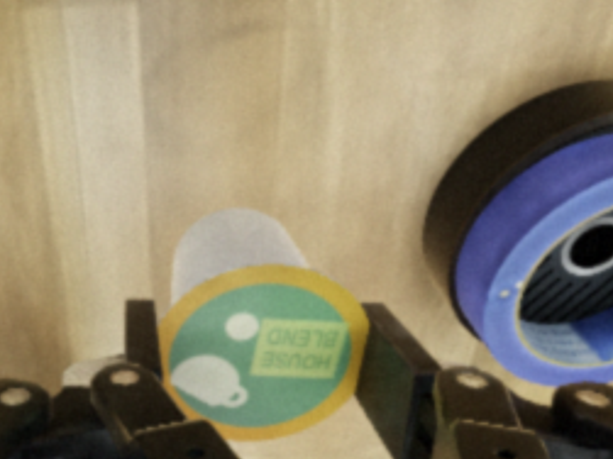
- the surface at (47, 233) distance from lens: 0.27 meters
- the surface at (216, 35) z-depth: 0.25 meters
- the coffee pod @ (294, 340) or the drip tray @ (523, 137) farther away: the drip tray
